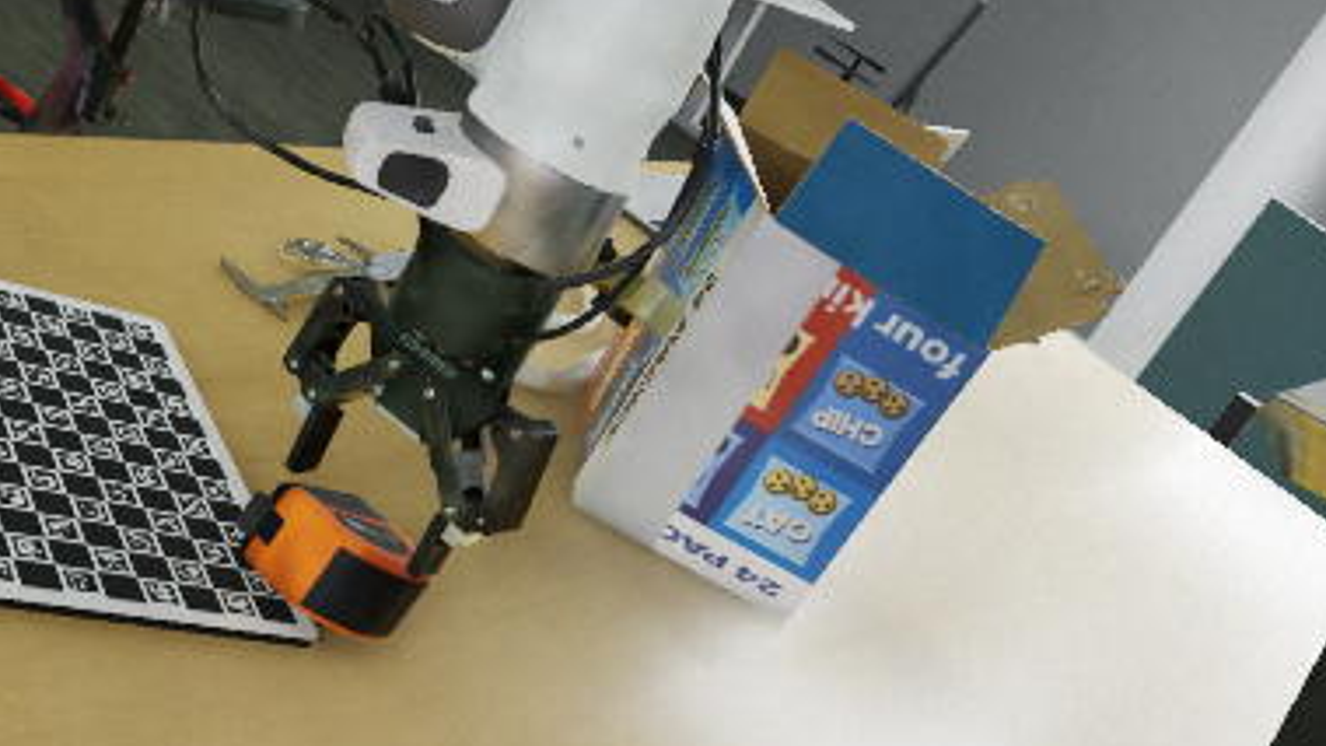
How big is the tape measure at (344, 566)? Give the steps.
Actual span ≈ 9.8 cm
Edges: (257, 490), (404, 619)
Apparent span = √((404 - 257)² + (619 - 490)²) = 196 px
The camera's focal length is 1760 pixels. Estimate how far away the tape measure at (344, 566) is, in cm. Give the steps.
Distance = focal length × actual span / apparent span = 1760 × 9.8 / 196 = 88.0 cm
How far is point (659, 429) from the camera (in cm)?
114.1
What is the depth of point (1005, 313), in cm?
108.3
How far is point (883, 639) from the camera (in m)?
1.25
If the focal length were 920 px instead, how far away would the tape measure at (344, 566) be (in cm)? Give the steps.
Distance = focal length × actual span / apparent span = 920 × 9.8 / 196 = 46.0 cm
